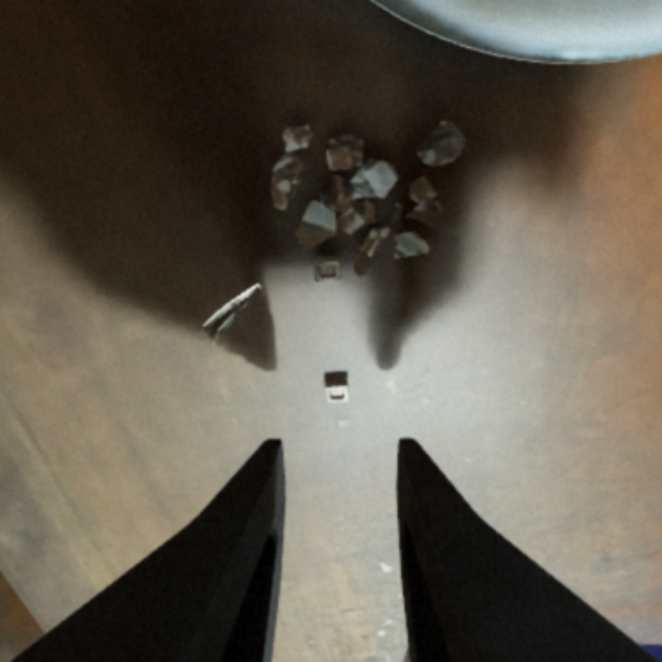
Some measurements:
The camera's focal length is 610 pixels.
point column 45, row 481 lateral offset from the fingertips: 2.8 in left
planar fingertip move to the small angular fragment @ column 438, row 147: 0.7 in right / 2.2 in up
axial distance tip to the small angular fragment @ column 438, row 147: 0.8 in
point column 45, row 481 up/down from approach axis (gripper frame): 1.0 in down
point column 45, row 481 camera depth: 5.8 in
